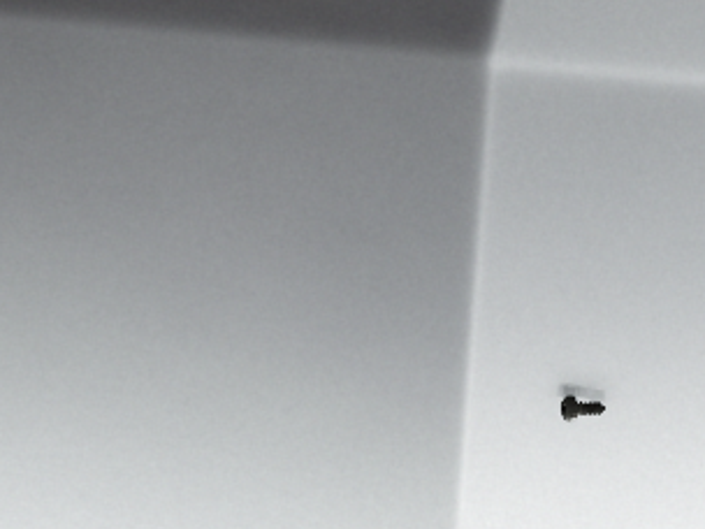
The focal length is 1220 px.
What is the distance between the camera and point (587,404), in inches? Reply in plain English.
Maybe 9.9 inches.
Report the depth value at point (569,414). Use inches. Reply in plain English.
Somewhere near 9.8 inches.
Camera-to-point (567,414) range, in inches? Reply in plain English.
9.8 inches from the camera.
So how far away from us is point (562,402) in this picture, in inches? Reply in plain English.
Close to 9.9 inches.
